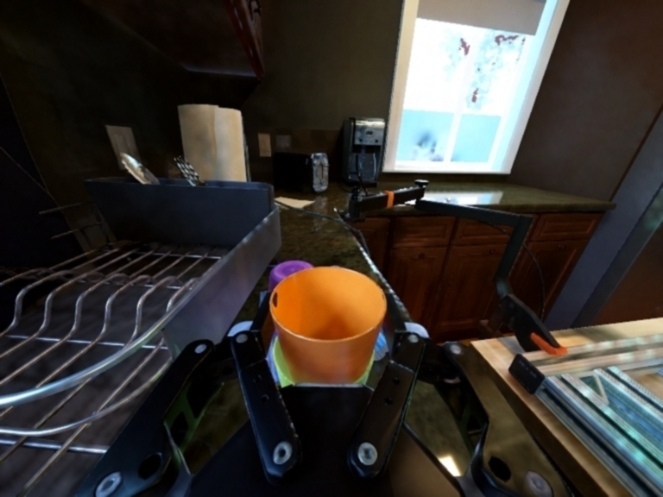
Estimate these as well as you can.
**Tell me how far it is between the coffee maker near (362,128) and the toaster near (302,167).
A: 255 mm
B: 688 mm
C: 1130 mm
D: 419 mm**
D: 419 mm

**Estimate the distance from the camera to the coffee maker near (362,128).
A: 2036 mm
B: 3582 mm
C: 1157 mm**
C: 1157 mm

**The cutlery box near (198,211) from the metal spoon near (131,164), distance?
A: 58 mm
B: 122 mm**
B: 122 mm

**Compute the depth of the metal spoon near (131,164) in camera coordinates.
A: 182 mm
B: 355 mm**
B: 355 mm

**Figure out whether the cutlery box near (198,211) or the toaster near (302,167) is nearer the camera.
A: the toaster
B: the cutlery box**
B: the cutlery box

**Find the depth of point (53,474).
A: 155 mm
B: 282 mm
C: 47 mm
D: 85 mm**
A: 155 mm

